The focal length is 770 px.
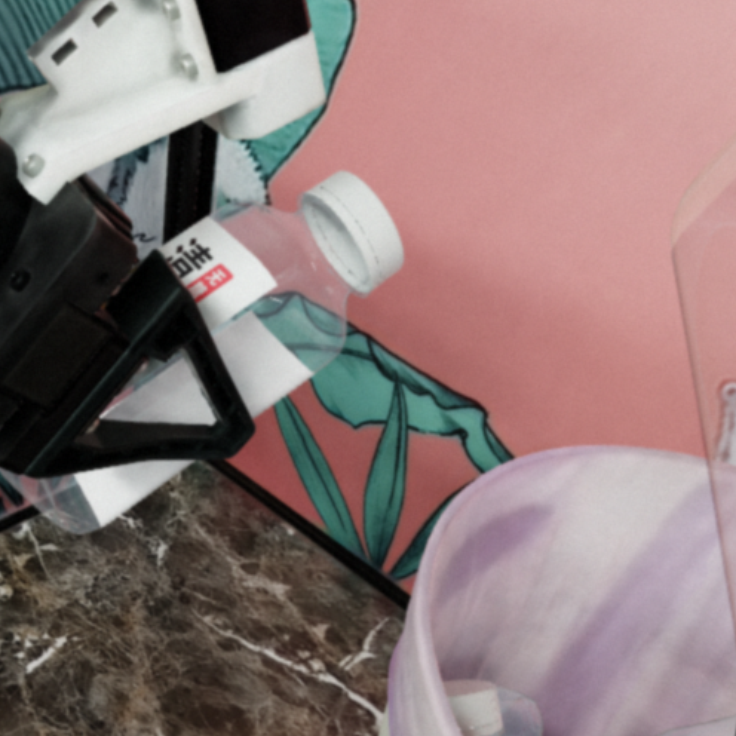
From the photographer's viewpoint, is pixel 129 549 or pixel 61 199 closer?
pixel 61 199

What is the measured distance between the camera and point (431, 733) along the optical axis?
221 mm

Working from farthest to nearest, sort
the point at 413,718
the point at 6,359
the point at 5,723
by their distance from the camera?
the point at 5,723, the point at 413,718, the point at 6,359

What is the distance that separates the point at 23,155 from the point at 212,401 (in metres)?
0.085

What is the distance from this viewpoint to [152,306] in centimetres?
19.3

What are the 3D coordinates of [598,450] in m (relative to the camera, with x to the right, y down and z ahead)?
(0.104, 0.038, 0.358)

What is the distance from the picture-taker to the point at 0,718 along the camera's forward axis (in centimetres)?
48.1

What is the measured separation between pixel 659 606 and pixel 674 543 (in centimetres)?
3.7

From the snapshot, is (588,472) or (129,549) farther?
(129,549)

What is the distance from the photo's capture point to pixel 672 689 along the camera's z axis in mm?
413

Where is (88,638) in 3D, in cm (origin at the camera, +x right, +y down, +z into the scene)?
(-21.0, 20.3, 55.0)

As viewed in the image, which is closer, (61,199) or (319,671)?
(61,199)

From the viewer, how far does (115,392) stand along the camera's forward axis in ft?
0.645

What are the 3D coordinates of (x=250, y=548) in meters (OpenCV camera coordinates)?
(-0.105, 0.160, 0.668)

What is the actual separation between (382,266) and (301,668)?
40.5 centimetres

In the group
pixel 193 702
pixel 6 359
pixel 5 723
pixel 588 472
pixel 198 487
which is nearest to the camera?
pixel 6 359

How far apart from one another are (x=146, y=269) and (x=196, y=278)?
1.60 inches

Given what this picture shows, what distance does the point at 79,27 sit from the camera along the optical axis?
0.628 feet

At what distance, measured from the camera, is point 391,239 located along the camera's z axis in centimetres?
26.5

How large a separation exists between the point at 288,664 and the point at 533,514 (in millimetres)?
299

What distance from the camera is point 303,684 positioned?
1.832 feet

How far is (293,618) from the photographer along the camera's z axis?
2.004ft

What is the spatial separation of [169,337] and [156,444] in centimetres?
4.0
